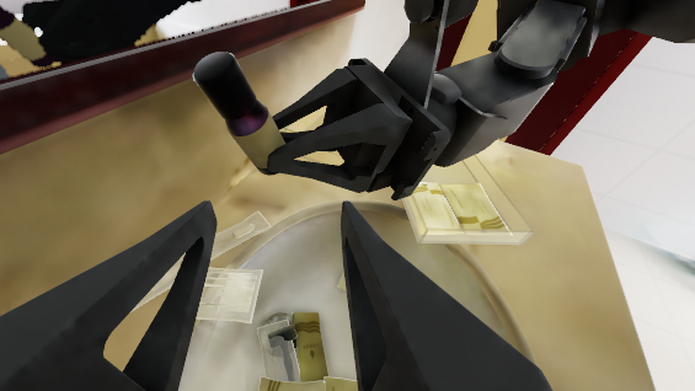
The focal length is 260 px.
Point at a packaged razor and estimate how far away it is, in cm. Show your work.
Pixel: (283, 353)
Opposite edges: (263, 356), (295, 350)
Span in the image = √((295 − 263)² + (356 − 350)²) = 33 px
Physical span ≈ 4.7 cm
Distance from the camera = focal length × physical span ÷ span in the image = 260 × 4.7 ÷ 33 = 37.0 cm
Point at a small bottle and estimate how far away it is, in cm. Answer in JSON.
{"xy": [252, 127], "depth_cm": 13.7}
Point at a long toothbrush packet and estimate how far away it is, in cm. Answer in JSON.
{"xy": [233, 235], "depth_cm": 33.5}
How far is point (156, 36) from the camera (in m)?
0.229
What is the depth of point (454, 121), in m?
0.199
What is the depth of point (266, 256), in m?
0.410
